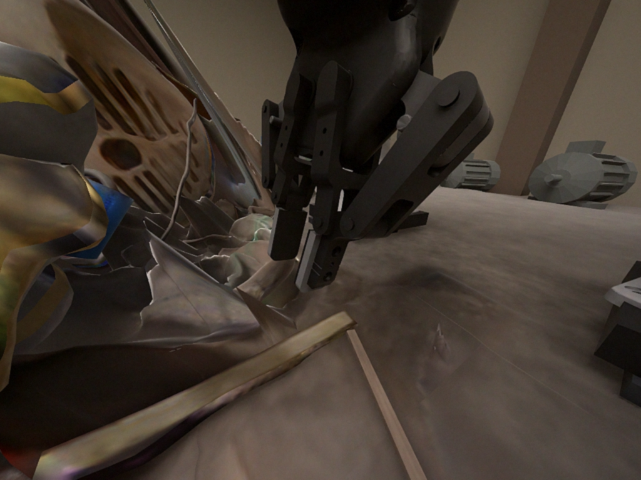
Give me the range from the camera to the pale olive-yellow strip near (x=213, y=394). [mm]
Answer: 102
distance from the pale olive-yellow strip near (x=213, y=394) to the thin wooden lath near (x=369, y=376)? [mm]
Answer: 88
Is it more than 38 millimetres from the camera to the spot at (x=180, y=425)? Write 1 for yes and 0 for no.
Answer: 1
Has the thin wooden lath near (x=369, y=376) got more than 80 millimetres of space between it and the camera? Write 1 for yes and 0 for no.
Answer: 1
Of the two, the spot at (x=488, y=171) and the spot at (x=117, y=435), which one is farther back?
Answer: spot at (x=488, y=171)
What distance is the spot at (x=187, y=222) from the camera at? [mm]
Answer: 337
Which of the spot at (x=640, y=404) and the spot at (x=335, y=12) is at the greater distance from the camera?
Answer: spot at (x=640, y=404)
